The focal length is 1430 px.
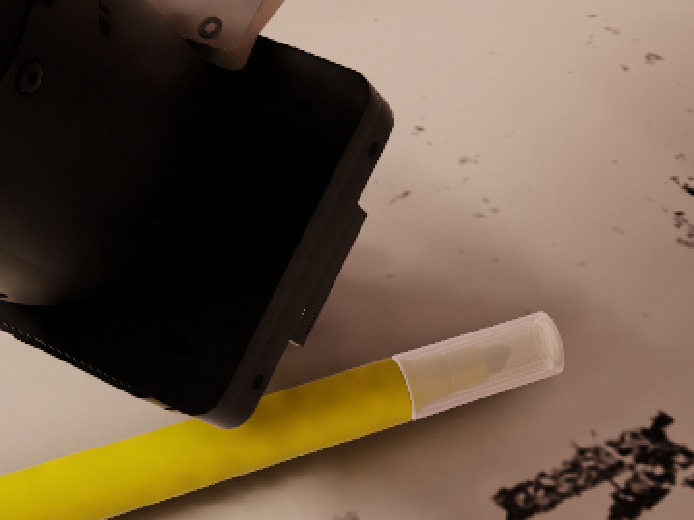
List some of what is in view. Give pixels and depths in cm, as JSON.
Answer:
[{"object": "yellow pen", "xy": [155, 461], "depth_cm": 30.3}]

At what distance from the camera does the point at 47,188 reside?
0.215 m

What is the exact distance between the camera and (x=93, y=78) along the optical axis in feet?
0.699

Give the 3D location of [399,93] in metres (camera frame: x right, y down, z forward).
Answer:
(0.015, -0.047, 0.405)

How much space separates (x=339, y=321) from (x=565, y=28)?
0.427 feet

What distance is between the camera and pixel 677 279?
347mm

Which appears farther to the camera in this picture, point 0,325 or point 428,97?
point 428,97

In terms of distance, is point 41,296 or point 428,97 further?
point 428,97

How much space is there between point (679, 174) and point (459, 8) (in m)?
0.095

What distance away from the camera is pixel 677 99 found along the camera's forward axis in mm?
395

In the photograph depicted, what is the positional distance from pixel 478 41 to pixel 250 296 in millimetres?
202

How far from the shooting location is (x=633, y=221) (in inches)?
14.27

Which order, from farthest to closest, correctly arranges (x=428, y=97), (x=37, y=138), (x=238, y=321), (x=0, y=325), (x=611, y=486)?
(x=428, y=97)
(x=611, y=486)
(x=0, y=325)
(x=238, y=321)
(x=37, y=138)

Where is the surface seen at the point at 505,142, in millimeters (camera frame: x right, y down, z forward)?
(43, -32, 387)

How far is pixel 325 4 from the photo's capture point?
437 mm

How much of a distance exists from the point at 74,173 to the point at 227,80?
43mm

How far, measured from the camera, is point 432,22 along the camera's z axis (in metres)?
0.427

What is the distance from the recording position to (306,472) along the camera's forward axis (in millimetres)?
316
